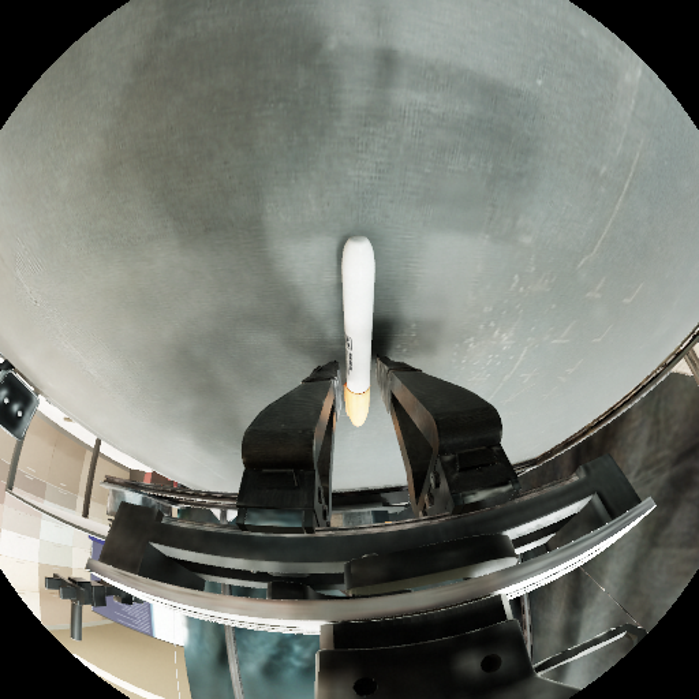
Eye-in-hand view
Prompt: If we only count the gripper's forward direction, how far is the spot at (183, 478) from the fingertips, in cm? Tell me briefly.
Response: Around 10.0 cm forward.

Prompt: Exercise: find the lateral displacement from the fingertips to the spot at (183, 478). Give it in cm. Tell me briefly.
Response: Estimate: 26.8 cm left.

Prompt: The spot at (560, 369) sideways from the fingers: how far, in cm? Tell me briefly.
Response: Close to 16.6 cm right.

